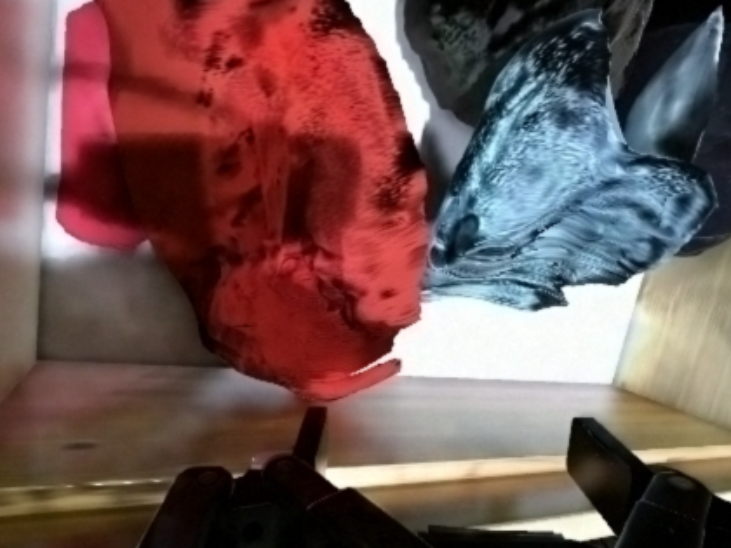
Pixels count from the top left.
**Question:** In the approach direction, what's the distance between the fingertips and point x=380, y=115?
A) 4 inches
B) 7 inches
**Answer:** A

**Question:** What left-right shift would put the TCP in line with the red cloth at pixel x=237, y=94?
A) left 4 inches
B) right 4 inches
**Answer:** A

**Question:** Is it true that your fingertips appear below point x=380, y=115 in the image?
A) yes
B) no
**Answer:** A

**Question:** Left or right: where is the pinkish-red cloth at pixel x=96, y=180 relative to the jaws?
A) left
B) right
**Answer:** A

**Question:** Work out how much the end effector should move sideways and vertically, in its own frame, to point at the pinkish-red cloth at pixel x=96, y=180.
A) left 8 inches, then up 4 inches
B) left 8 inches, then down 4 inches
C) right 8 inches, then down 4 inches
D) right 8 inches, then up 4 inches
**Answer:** A

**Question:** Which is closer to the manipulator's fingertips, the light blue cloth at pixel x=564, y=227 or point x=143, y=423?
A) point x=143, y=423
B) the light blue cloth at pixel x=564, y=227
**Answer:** A

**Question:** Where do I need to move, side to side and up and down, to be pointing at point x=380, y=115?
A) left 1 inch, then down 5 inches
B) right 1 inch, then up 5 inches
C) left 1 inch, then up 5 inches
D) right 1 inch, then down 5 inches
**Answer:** C

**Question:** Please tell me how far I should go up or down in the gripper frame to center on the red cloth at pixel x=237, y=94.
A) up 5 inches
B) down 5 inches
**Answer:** A

